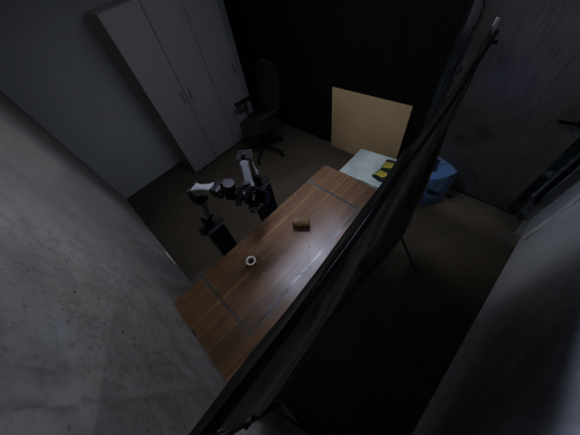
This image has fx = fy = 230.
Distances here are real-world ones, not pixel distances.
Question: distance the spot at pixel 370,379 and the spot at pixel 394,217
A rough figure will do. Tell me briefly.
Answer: About 132 cm.

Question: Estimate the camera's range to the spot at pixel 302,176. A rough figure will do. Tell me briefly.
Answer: The camera is 307 cm from the spot at pixel 302,176.

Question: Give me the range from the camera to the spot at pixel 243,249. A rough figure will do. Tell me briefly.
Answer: It's about 152 cm away.

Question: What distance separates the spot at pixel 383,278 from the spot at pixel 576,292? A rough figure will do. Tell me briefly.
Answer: Straight line: 117 cm.

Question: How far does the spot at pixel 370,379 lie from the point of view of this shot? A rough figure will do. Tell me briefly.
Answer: Approximately 175 cm.

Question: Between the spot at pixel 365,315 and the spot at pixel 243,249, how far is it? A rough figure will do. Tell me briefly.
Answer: Around 124 cm, point to point.

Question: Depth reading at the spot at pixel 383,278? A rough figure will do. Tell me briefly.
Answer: Estimated at 217 cm.

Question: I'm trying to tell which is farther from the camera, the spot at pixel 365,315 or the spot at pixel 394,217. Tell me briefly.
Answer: The spot at pixel 365,315 lies farther out.

